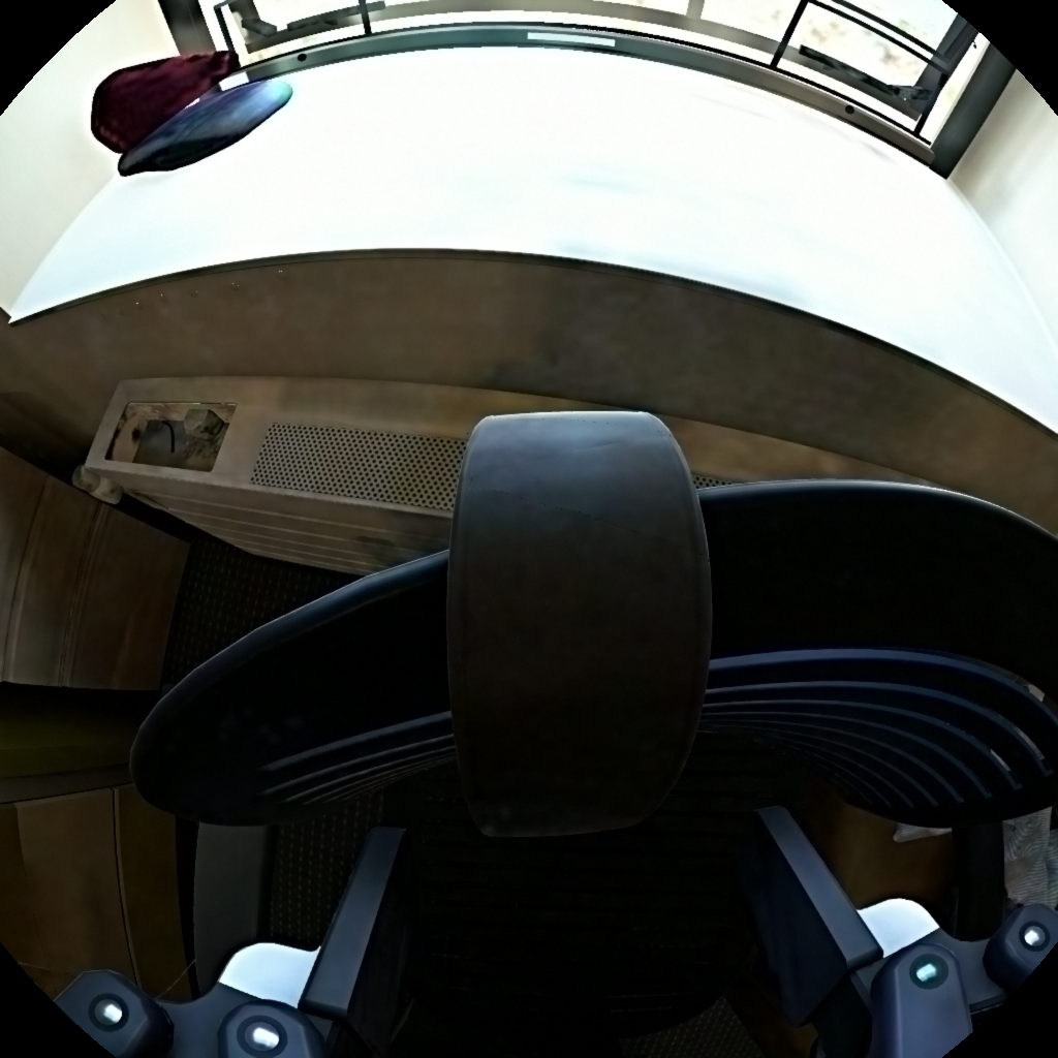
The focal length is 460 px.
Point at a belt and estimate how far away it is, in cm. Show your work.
Position in the image: (571, 629)
Endpoints: (446, 624), (711, 624)
Size in pixels = 711 − 446 = 265 px
Actual size ≈ 3.6 cm
Distance from the camera = focal length × actual size ÷ size in pixels = 460 × 3.6 ÷ 265 = 6.2 cm
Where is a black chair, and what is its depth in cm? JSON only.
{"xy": [203, 751], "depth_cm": 7.4}
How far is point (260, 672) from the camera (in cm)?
6.6
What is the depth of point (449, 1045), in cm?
45.9
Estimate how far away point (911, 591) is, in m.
0.09
